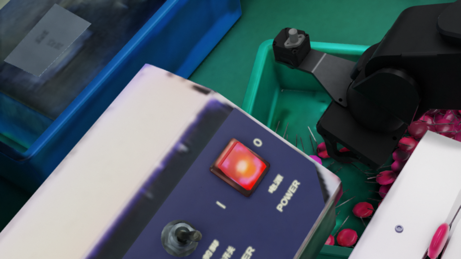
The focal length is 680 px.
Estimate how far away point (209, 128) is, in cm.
36.6
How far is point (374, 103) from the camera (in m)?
0.539
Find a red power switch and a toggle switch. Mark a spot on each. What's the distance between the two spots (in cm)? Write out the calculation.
Red power switch: at (234, 164), depth ≈ 35.4 cm
Toggle switch: at (181, 234), depth ≈ 33.0 cm
Difference in the image plane ≈ 4.2 cm
Depth difference = 35.4 − 33.0 = 2.4 cm
Total distance = √(difference in the image plane² + depth difference²) = √(4.2² + 2.4²) = 4.8 cm
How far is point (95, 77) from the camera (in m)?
0.649
